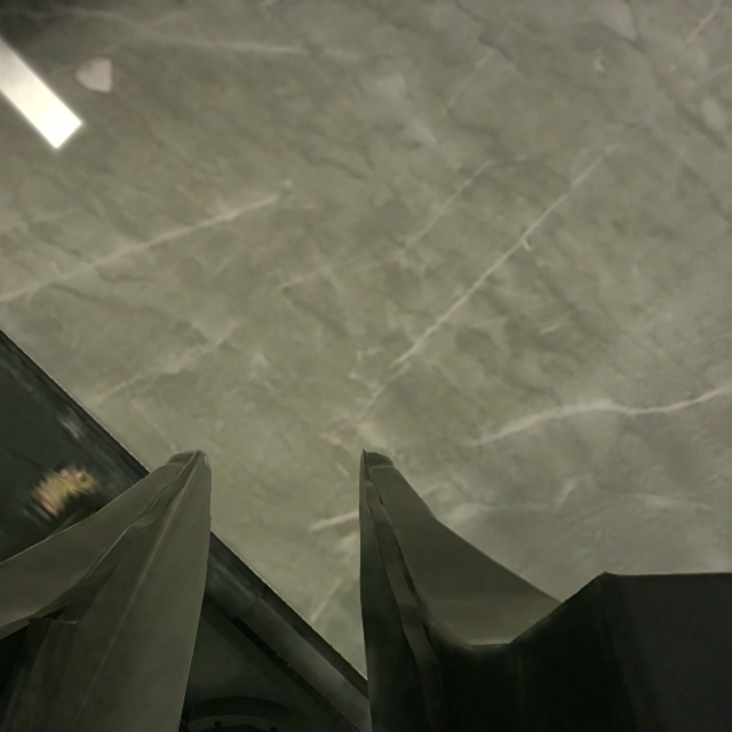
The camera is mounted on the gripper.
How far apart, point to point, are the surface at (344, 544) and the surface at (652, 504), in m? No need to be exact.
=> It comes to 0.10 meters.
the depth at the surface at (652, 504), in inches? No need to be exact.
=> Looks like 10 inches.
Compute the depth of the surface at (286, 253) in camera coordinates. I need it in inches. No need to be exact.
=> Estimated at 9 inches.
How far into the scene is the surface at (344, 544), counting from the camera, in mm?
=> Roughly 264 millimeters.
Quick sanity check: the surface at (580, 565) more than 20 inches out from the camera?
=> no
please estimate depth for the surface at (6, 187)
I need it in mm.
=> 234 millimeters from the camera.
